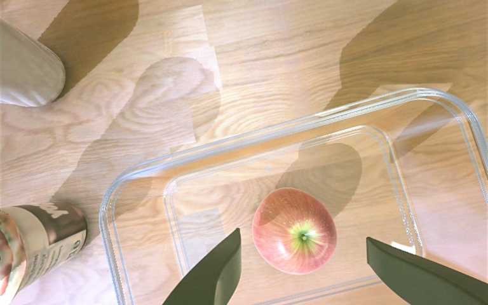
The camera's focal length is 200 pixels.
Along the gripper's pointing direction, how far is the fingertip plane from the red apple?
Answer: 9 mm.
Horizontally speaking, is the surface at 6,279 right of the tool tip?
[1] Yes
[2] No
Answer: [2] No
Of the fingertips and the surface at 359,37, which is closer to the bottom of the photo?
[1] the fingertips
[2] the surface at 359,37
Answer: [1] the fingertips
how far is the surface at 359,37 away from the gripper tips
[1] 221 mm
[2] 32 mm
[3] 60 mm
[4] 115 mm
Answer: [1] 221 mm
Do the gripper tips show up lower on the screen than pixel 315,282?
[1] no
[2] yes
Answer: [1] no
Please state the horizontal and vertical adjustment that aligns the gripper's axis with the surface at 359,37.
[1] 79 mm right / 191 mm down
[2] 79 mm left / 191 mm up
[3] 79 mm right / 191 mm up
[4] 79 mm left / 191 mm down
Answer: [3] 79 mm right / 191 mm up
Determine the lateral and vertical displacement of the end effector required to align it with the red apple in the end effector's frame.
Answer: 9 mm left / 9 mm up.
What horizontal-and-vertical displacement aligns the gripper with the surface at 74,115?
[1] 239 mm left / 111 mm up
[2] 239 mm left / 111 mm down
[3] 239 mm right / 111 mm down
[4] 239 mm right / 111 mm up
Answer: [1] 239 mm left / 111 mm up
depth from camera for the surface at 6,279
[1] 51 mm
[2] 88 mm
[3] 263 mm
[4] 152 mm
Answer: [4] 152 mm
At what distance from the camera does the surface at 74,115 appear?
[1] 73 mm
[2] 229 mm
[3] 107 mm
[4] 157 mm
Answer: [2] 229 mm
